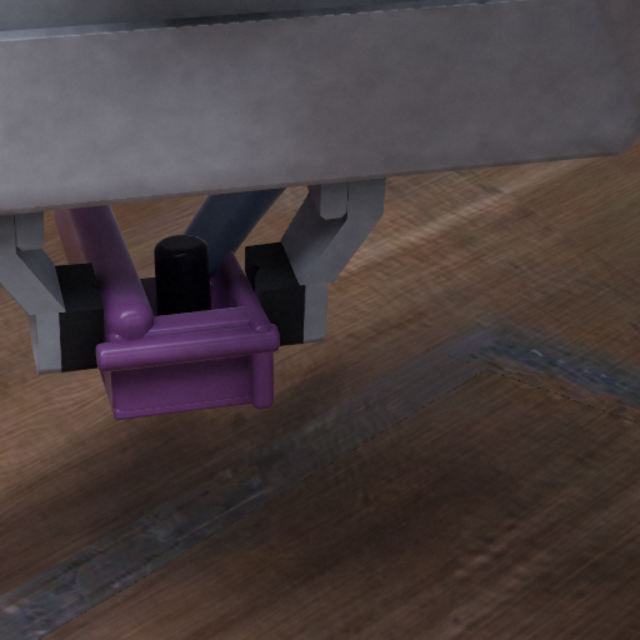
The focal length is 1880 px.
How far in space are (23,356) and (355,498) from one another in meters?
0.145

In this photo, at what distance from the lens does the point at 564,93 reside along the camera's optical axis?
14.82 inches

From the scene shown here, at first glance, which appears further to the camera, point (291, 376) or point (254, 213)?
point (291, 376)

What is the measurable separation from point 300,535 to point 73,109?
0.203 meters

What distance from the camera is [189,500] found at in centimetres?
54.2

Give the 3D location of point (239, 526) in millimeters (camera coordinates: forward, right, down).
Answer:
(529, -23, 58)

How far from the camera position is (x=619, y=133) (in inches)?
15.18

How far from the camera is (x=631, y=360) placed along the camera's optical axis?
0.620 meters

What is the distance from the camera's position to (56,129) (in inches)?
13.93

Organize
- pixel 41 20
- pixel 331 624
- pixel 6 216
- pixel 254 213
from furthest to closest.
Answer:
pixel 331 624, pixel 254 213, pixel 6 216, pixel 41 20

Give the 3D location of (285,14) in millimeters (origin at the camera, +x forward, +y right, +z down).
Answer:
(354, -6, -58)

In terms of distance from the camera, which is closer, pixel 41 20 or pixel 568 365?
pixel 41 20

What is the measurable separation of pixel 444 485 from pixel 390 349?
9.1 centimetres

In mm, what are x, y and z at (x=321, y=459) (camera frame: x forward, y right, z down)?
(563, 1, 42)

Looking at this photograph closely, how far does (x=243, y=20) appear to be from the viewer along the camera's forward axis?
35.1cm

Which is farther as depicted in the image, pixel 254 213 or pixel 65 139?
pixel 254 213

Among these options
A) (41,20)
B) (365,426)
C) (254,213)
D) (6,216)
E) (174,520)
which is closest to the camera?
(41,20)

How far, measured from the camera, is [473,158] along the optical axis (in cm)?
38.1

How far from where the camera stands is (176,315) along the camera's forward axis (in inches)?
15.52

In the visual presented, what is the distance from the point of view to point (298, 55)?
35.8 cm

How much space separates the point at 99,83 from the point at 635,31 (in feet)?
0.347

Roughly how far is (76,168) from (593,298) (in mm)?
339

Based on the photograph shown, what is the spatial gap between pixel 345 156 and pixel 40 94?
6.2 cm
